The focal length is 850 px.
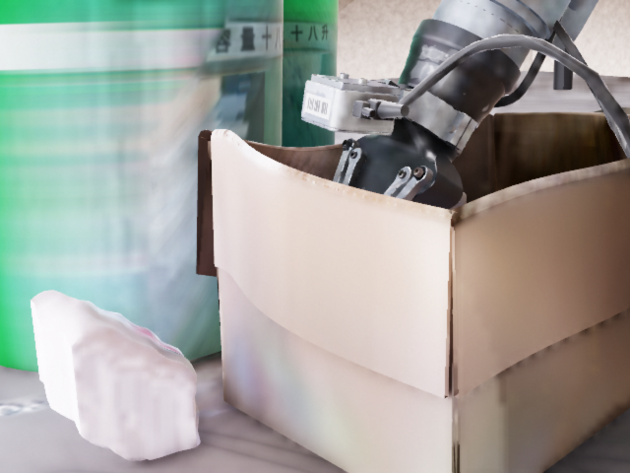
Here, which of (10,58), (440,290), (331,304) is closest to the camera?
(440,290)

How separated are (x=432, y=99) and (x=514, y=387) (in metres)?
0.176

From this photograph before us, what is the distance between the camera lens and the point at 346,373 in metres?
0.411

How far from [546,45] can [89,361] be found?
0.268m

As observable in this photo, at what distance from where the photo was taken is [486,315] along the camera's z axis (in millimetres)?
364

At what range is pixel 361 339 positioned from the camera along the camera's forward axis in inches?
15.13

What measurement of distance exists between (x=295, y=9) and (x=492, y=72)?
0.410 meters

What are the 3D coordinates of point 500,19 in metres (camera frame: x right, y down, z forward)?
(0.107, -0.125, 0.486)

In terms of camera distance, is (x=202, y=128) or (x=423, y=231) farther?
(x=202, y=128)

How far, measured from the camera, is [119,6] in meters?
0.501

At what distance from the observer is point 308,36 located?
875 millimetres

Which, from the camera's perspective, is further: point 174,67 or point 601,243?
point 174,67

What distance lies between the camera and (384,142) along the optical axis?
0.523 m

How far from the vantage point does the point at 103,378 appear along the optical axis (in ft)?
1.410

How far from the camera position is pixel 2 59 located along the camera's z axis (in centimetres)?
50.6

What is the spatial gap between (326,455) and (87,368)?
0.432ft

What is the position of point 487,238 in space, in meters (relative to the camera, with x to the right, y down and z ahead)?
(0.073, 0.001, 0.357)

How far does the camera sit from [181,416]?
0.457 metres

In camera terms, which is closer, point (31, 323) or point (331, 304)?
point (331, 304)

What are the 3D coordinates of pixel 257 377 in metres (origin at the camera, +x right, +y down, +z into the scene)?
(-0.033, 0.081, 0.485)

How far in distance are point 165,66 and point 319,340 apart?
21.6cm

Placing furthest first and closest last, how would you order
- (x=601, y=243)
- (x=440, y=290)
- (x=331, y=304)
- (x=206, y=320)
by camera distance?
(x=206, y=320) → (x=601, y=243) → (x=331, y=304) → (x=440, y=290)
